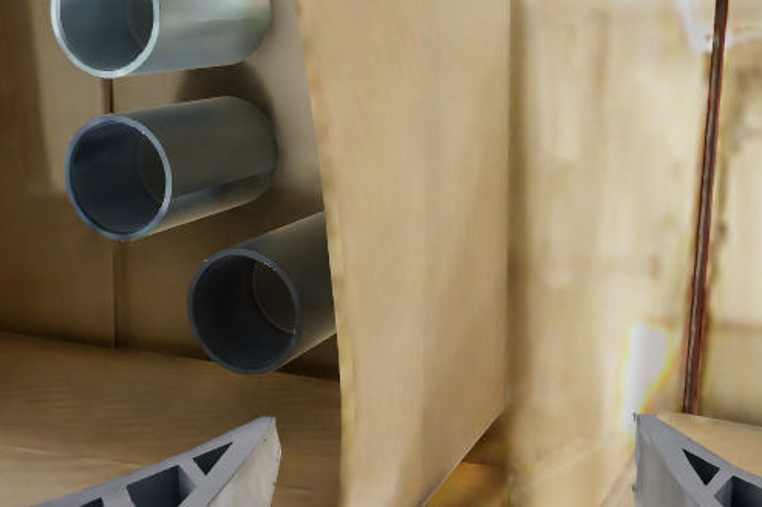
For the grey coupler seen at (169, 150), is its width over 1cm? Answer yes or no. yes
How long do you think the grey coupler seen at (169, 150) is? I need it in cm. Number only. 5.3
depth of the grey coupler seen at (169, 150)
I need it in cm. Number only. 25.6
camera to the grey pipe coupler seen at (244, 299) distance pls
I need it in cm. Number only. 27.6
